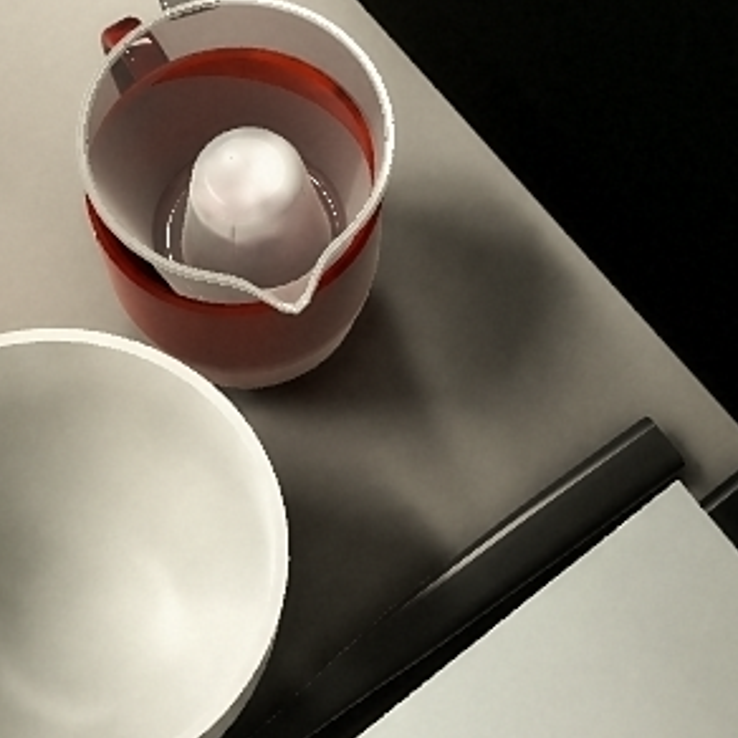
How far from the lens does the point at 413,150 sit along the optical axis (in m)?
0.823

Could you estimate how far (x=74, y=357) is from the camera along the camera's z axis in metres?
0.731

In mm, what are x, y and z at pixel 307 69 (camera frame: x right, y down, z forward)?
(-18, -85, 748)

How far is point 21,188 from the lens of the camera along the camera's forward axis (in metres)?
0.820

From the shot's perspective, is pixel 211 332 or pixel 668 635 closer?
pixel 668 635

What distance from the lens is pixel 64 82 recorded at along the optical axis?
0.833 metres

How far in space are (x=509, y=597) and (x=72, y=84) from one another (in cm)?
21.5

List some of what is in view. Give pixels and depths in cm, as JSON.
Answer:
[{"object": "measuring cup", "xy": [135, 140], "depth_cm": 75.4}, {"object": "white bowl", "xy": [36, 665], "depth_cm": 75.6}]

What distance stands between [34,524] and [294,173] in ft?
0.428

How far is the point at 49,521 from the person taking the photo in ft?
2.523

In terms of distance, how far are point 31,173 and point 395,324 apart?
0.405 feet

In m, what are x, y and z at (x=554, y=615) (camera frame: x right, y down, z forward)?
(0.047, 0.063, 0.676)

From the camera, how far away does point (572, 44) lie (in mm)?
883

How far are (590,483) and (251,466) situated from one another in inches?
4.35

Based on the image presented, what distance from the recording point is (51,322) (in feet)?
2.636

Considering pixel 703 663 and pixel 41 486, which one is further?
pixel 41 486

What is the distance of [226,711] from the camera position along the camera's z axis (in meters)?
0.685
